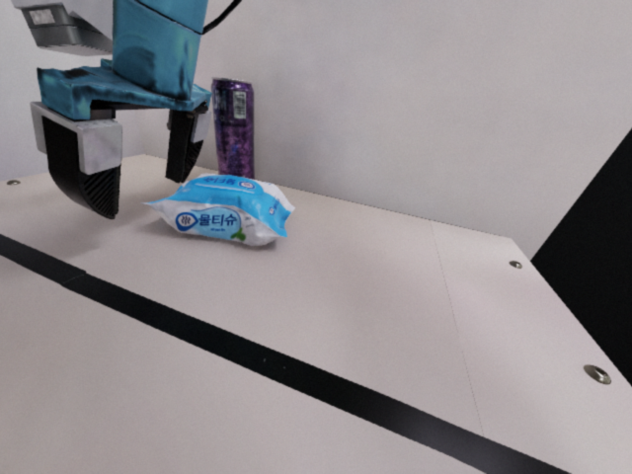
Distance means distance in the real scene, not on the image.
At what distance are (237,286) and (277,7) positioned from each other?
37.3 cm

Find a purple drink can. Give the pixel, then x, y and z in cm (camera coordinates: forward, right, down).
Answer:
(233, 123), at (30.5, -11.2, -15.1)

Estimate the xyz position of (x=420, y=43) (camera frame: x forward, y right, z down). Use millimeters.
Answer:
(294, 124, -234)

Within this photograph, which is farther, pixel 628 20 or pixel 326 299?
pixel 628 20

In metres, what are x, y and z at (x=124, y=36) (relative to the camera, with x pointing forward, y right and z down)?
(0.156, -0.136, -0.142)

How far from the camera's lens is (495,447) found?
13.2cm

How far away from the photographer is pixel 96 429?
0.107 metres

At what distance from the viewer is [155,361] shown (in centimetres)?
13.8

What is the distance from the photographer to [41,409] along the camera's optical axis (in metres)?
0.109

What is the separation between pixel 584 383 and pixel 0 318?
401 millimetres

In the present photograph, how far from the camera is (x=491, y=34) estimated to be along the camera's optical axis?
0.903 ft

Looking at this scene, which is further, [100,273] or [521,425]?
[100,273]

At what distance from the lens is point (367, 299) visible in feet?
0.696

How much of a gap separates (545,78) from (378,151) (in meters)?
0.187

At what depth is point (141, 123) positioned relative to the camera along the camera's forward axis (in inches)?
18.31

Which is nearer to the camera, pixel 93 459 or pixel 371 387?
pixel 93 459

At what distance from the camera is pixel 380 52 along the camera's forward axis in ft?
1.010

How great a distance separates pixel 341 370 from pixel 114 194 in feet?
0.763
